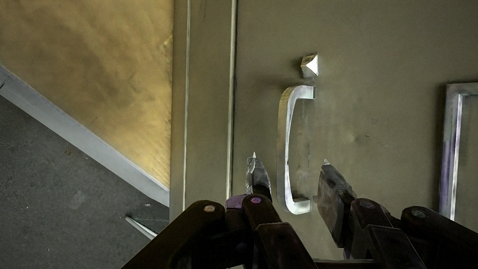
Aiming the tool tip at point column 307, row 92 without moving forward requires twenty-four millimetres right and thirty-eight millimetres up.
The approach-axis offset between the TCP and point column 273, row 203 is eighty-four millimetres.
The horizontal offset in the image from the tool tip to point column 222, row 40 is forty millimetres left.
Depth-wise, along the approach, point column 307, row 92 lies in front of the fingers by seventy-one millimetres.
